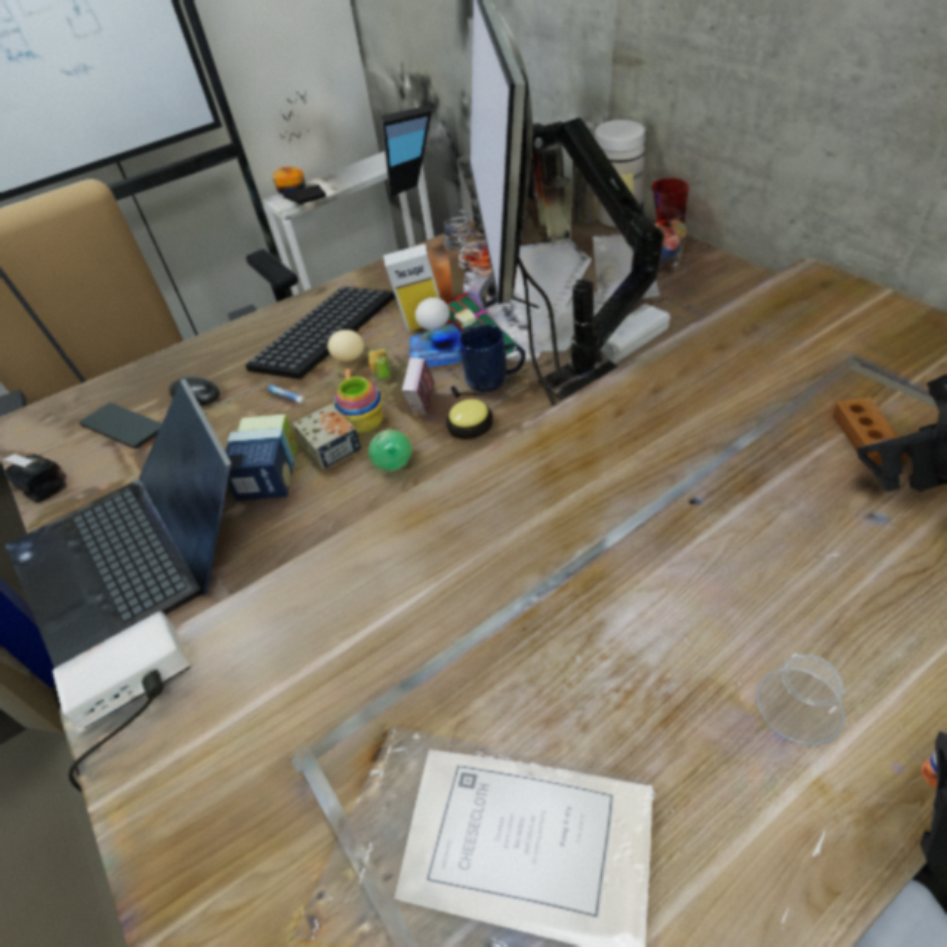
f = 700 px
Input: How much jaw opening does the green ball at (386,450) require (cm)?
Output: I'd say 6.9 cm.
Input: Which one is less deep in the scene, the clear plastic cup at (811,712) or the white power box at (129,653)?
Output: The clear plastic cup is closest.
Input: Edge to edge, how wide is the white power box at (129,653) (cm)?
Output: It's about 8.2 cm across.
Input: Of the black laptop at (159,568) and the sugar carton at (406,265), which has the smaller depth?
Output: The nearer one is the black laptop.
